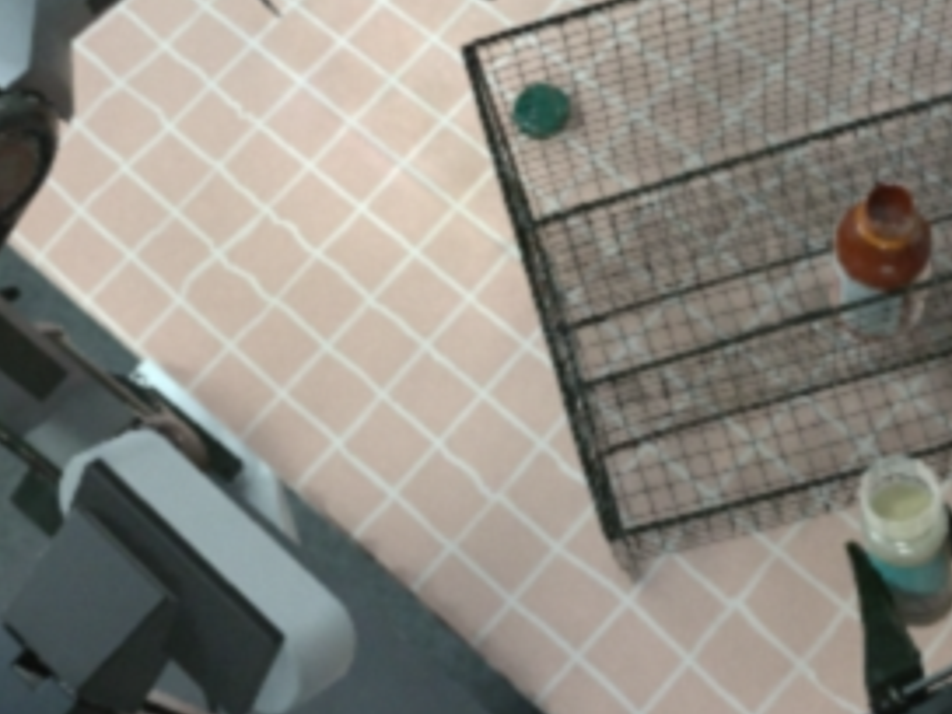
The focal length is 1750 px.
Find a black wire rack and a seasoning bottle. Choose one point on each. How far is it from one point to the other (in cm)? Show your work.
Black wire rack: at (474, 68), depth ≈ 86.1 cm
Seasoning bottle: at (922, 575), depth ≈ 75.3 cm
Difference across the image ≈ 29.6 cm
Depth difference = 86.1 − 75.3 = 10.8 cm
Distance = √(difference across the image² + depth difference²) = √(29.6² + 10.8²) = 31.5 cm
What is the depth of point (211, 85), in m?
1.159
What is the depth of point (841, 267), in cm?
90.0
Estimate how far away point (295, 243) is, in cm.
110.0
